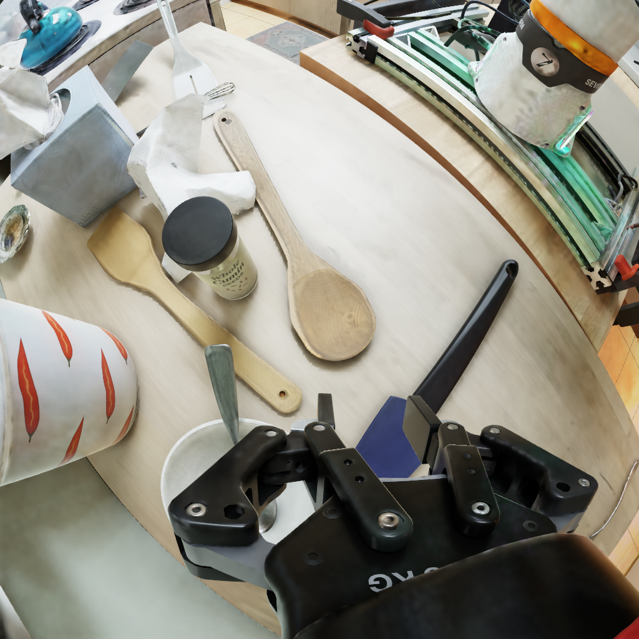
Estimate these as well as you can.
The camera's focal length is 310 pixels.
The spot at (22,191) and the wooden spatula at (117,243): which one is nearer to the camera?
It's the spot at (22,191).
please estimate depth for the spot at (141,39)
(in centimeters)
Approximately 43 centimeters.
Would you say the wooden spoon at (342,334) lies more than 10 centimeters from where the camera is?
yes
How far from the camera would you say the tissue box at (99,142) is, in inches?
Maybe 8 inches.
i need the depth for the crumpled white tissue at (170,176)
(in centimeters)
Somewhere near 25 centimeters.
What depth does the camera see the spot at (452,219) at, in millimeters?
Looks like 310 millimeters.
